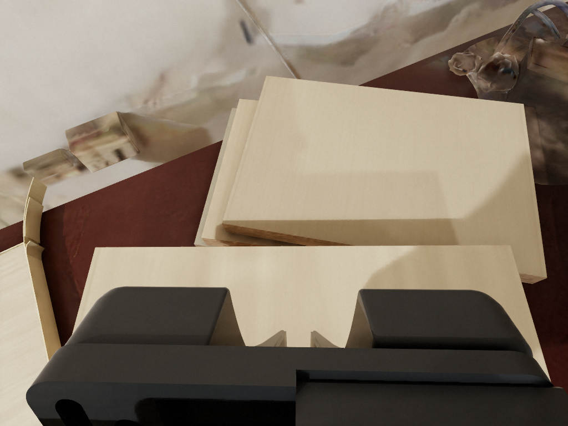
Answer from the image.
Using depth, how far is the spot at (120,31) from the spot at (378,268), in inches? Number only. 25.2
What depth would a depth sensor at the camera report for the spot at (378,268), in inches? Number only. 8.6
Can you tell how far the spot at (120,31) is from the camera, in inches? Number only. 24.0
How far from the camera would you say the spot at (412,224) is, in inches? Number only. 11.6
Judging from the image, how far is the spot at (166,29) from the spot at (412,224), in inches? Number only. 23.6
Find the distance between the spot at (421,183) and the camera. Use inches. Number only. 12.3
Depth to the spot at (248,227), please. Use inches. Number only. 11.8
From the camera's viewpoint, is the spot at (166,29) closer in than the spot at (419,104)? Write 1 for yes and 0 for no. 0
